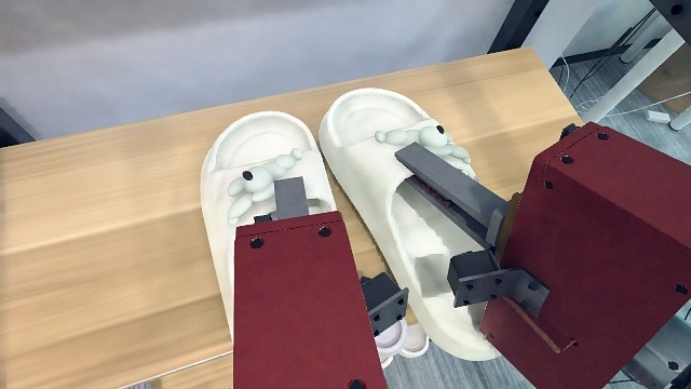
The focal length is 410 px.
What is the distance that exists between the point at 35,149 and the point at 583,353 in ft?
1.49

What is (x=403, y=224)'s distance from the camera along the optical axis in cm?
33.6

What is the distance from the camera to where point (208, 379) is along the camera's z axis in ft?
2.08

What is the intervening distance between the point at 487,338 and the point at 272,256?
204 mm

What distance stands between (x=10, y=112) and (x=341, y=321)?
1.472ft

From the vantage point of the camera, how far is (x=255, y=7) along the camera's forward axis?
391mm

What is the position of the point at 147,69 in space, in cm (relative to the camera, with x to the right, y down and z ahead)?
(-20.0, -12.6, 41.5)

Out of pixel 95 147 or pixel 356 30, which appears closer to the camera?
pixel 95 147

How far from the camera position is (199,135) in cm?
40.1

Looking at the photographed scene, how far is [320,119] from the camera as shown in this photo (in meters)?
0.42

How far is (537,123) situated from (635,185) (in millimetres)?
312

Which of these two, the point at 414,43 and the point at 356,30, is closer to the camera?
the point at 356,30

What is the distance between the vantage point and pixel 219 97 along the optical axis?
1.586ft

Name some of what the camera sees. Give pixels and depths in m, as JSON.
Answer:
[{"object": "white bar", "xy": [636, 72], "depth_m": 1.270}]

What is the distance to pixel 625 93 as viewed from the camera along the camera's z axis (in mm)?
1336

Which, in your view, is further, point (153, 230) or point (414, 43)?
point (414, 43)

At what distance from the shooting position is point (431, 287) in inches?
12.44

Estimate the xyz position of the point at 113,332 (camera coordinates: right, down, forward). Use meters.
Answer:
(-0.178, 0.106, 0.316)
